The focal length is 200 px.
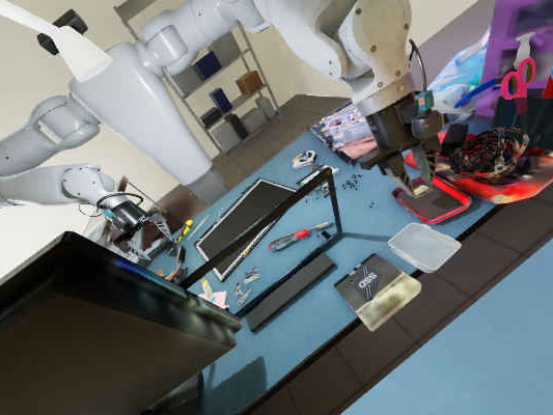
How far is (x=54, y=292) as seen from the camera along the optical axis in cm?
13.7

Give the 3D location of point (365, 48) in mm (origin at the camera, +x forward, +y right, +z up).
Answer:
(261, 109, 199)

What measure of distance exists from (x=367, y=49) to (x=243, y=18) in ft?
1.099

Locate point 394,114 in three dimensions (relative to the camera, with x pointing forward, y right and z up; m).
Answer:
(0.305, 0.168, 0.134)

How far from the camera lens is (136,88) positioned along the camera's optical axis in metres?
0.535

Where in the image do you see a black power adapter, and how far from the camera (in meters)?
(454,133), 0.424 meters

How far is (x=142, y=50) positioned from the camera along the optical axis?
0.514 metres

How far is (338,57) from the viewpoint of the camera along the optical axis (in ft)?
0.930

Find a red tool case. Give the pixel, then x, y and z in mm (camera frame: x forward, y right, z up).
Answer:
(529, 164), at (361, 408, 69)

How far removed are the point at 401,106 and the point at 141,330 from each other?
425 millimetres

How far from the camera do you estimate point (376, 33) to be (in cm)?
25.7

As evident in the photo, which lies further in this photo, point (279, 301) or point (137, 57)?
point (137, 57)

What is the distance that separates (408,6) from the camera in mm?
256

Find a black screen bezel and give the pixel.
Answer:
(197, 274)

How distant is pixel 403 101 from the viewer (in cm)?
29.8

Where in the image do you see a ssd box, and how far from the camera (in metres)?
(382,300), 0.313 metres

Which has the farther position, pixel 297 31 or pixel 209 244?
pixel 209 244

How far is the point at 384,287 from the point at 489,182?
0.851 feet

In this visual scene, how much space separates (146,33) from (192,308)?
0.672 meters

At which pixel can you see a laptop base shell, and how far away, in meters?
[351,155], 0.592 meters

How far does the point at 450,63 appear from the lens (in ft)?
1.755

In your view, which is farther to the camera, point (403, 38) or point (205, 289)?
point (205, 289)

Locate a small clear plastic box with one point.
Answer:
[437,249]
